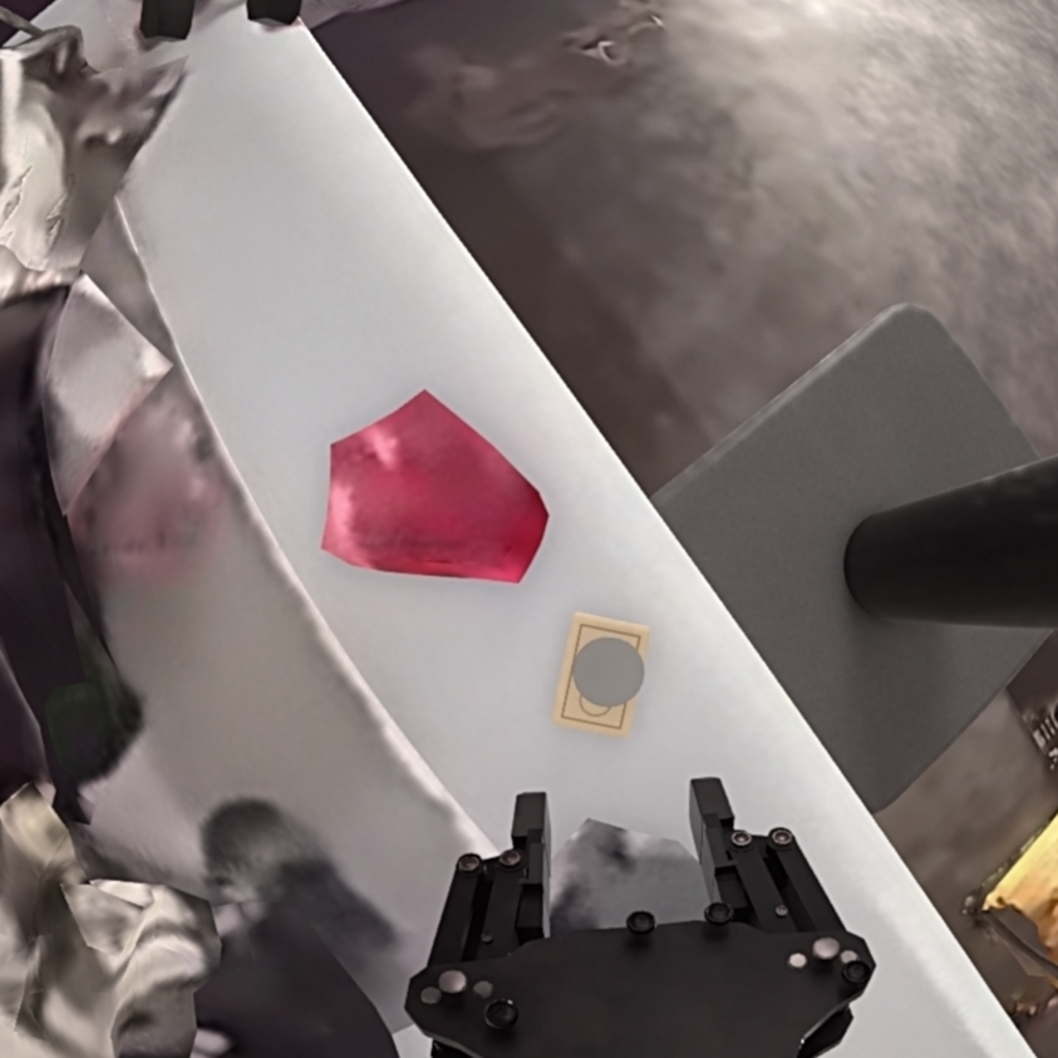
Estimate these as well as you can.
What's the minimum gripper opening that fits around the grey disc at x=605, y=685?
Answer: Approx. 2.2cm
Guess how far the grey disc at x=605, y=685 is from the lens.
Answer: Approx. 19.7cm
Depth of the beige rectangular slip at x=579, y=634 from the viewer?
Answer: Approx. 20.1cm
